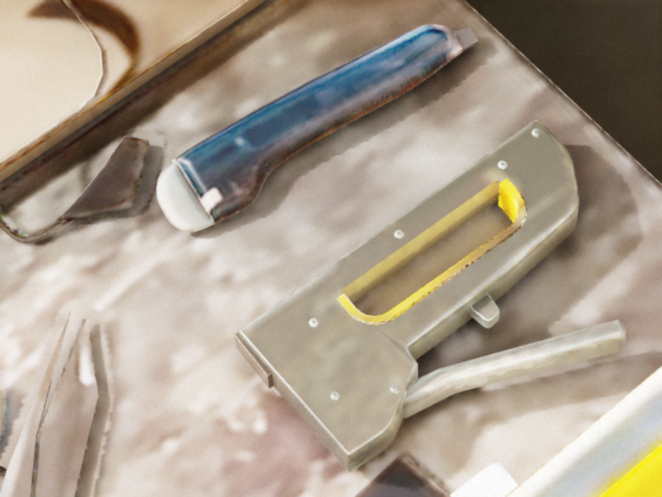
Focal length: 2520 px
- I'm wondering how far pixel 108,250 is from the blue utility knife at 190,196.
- Close to 4.0 cm.
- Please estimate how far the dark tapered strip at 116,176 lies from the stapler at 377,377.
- Around 14.1 cm, point to point.
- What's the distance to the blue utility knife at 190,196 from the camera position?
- Looks like 102.2 cm.
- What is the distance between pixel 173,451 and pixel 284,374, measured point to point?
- ~5.5 cm
